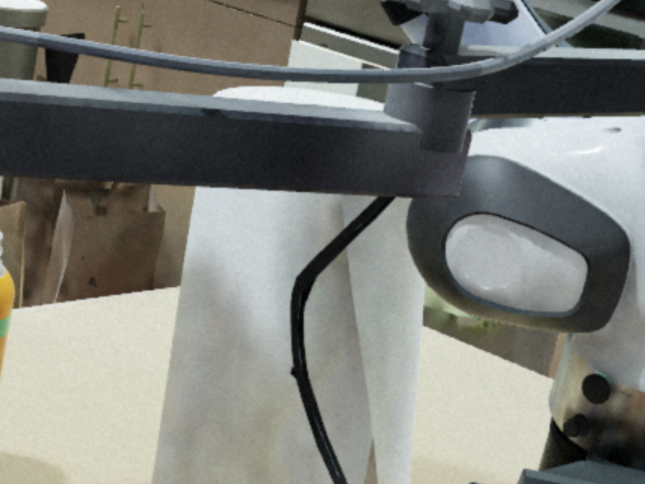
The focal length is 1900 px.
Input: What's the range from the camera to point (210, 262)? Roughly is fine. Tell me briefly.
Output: I'd say 117 cm.
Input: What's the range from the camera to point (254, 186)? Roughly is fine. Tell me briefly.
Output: I'd say 58 cm.
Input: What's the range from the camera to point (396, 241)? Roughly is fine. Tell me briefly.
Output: I'd say 115 cm.
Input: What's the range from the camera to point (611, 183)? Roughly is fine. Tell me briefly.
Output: I'd say 93 cm.
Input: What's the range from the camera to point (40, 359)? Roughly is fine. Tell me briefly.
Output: I'd say 151 cm.
